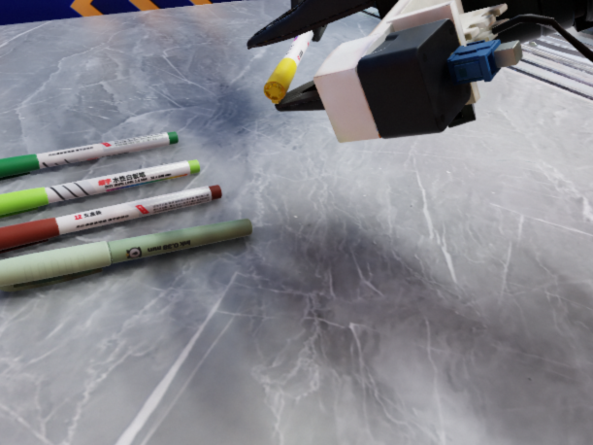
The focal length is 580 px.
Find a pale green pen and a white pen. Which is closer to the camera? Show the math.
Pale green pen: pixel (196, 234), depth ≈ 31.7 cm
White pen: pixel (154, 175), depth ≈ 38.0 cm
Comparison: 31.7 < 38.0
Answer: pale green pen
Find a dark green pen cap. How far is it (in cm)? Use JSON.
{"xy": [17, 166], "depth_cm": 38.5}
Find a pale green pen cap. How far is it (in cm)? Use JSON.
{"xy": [44, 275], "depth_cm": 28.7}
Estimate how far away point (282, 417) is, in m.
0.23
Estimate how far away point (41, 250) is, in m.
0.32
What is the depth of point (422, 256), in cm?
31.9
